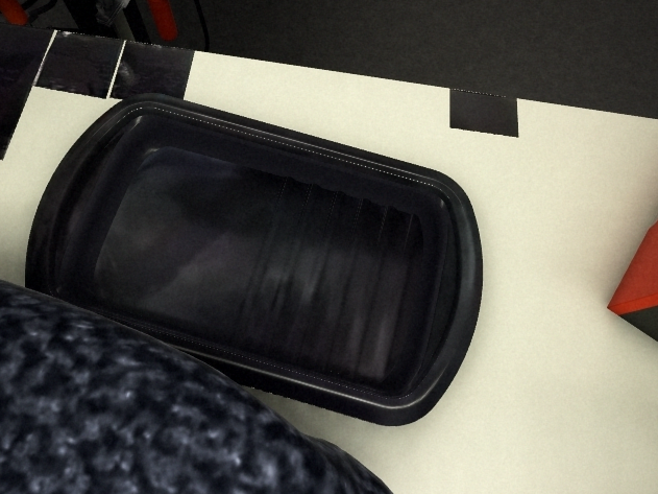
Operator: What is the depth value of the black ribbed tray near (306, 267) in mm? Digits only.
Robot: 277
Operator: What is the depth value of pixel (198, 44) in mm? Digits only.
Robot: 1264
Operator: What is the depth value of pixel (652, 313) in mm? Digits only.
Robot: 268
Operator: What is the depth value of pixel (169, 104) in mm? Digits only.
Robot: 273
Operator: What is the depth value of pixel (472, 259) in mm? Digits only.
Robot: 259
